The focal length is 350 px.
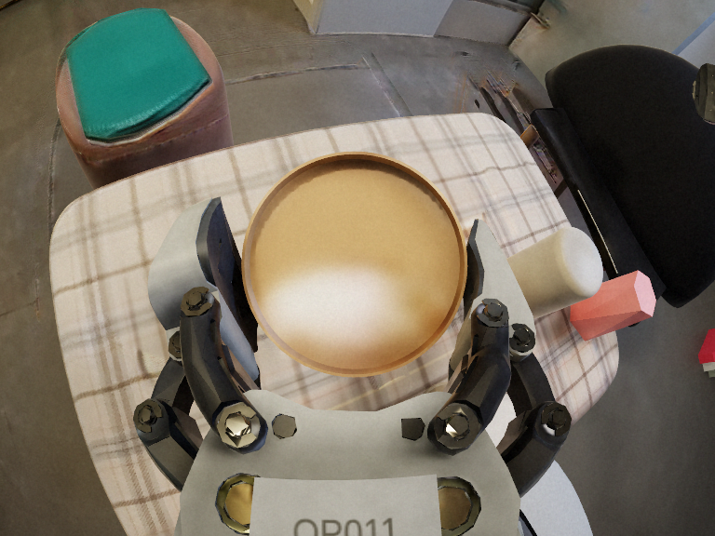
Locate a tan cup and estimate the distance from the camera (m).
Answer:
[328,257], 0.113 m

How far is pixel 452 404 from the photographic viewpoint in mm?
62

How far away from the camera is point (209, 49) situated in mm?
430

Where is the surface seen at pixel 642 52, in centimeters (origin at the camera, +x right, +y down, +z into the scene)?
(65.8, -49.7, 48.9)

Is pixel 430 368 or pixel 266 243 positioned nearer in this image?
pixel 266 243

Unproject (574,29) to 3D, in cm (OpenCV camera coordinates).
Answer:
(107.6, -118.2, 117.9)

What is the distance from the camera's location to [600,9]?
100.6cm

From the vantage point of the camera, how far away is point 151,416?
0.069m

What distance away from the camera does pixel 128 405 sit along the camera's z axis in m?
0.220

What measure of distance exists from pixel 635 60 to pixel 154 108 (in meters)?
0.939

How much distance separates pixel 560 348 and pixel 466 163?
0.825 feet

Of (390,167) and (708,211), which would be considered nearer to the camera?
(390,167)

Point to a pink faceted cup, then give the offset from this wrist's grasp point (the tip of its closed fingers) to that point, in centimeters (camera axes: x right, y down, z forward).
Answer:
(605,313), offset (28.3, 7.1, 19.0)

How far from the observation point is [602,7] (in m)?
0.988

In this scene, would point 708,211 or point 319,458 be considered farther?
point 708,211

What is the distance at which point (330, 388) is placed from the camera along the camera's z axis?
27.2 centimetres

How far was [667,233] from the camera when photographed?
1.725 feet

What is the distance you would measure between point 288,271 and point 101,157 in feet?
1.344
